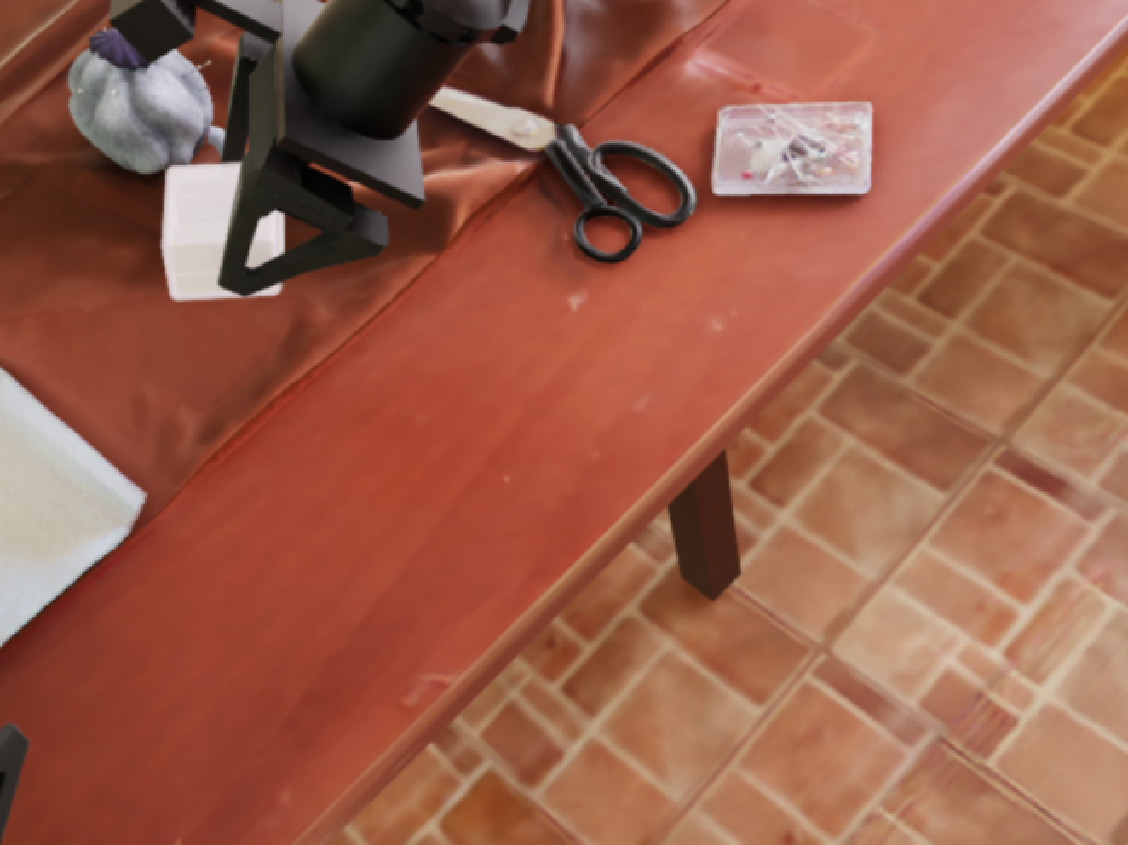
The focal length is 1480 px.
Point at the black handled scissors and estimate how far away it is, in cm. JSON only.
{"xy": [462, 103], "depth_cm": 84.2}
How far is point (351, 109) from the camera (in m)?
0.583
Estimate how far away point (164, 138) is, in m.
0.841
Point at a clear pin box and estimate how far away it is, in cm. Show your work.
Location: (769, 142)
Edge pixels: (713, 148), (870, 148)
Size in the image = 870 − 713 = 157 px
Physical size ≈ 7.7 cm
Distance = focal length × physical size ÷ size in the image = 1480 × 7.7 ÷ 157 = 72.6 cm
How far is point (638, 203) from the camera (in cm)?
77.0
